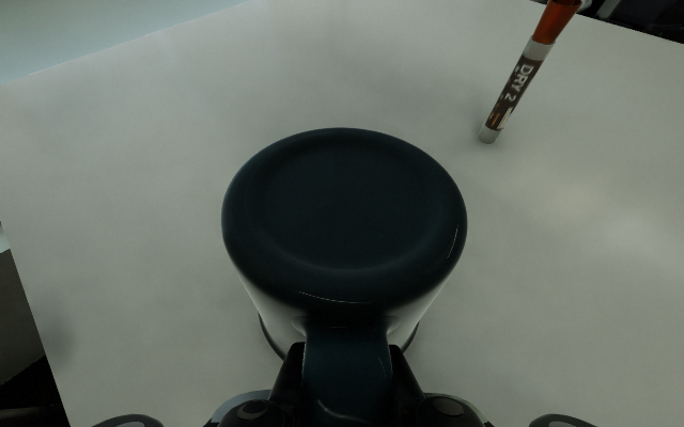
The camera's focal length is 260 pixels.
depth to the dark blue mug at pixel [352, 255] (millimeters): 84
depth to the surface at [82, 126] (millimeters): 276
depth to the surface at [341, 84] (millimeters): 319
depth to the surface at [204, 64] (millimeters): 344
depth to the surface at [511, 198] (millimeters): 225
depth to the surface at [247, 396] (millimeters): 65
